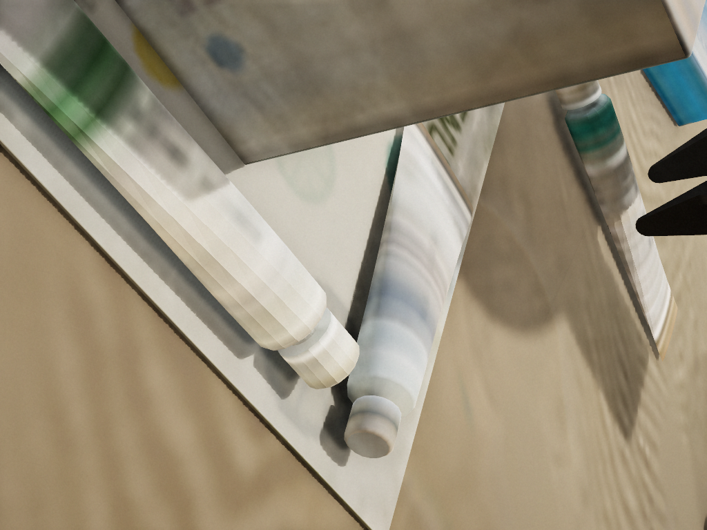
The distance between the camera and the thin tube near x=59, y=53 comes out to 169 mm.
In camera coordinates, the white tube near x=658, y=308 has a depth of 415 mm.
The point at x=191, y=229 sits 183 mm from the camera.
